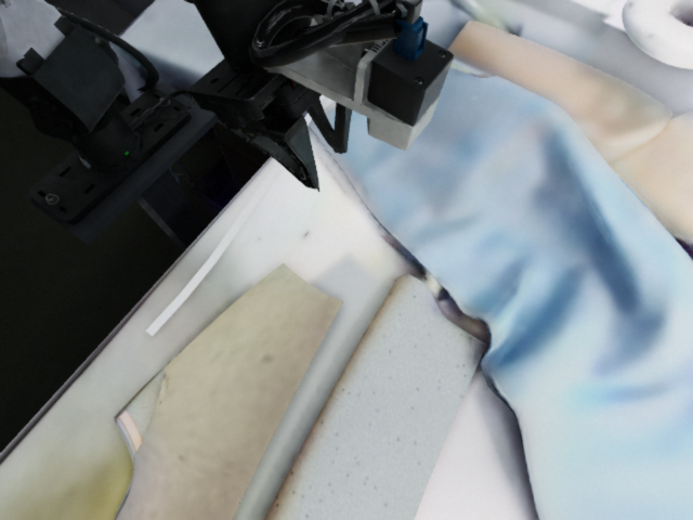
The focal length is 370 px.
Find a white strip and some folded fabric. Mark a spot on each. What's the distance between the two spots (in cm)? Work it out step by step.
White strip: pixel (223, 247), depth ≈ 43.3 cm
Folded fabric: pixel (349, 445), depth ≈ 34.3 cm
Gap across the image ≈ 23.7 cm
Depth gap = 43.3 - 34.3 = 9.0 cm
Distance = √(gap across the image² + depth gap²) = √(23.7² + 9.0²) = 25.4 cm
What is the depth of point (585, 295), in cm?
38.1
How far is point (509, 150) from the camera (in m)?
0.42
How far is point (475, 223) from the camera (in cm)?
42.5
